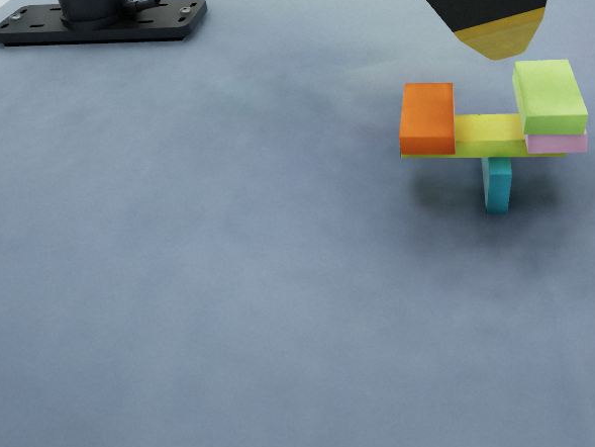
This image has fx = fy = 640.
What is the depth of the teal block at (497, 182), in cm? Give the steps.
True size ≈ 3.4 cm
Opposite edges: (495, 156), (501, 215)
Size in the image = √((501 - 495)² + (215 - 156)²) = 59 px
Distance = focal length · true size / size in the image = 640 · 3.4 / 59 = 36.9 cm
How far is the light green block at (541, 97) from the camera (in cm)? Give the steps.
True size ≈ 3.7 cm
Opposite edges: (515, 97), (581, 97)
Size in the image = 581 - 515 = 66 px
Distance = focal length · true size / size in the image = 640 · 3.7 / 66 = 35.9 cm
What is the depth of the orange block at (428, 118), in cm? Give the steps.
True size ≈ 3.0 cm
Opposite edges: (401, 118), (454, 118)
Size in the image = 454 - 401 = 53 px
Distance = focal length · true size / size in the image = 640 · 3.0 / 53 = 36.2 cm
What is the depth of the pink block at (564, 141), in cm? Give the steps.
True size ≈ 3.1 cm
Opposite edges: (526, 145), (586, 140)
Size in the image = √((586 - 526)² + (145 - 140)²) = 60 px
Distance = focal length · true size / size in the image = 640 · 3.1 / 60 = 33.1 cm
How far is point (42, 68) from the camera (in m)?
0.579
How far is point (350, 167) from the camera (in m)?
0.419
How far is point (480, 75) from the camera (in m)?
0.505
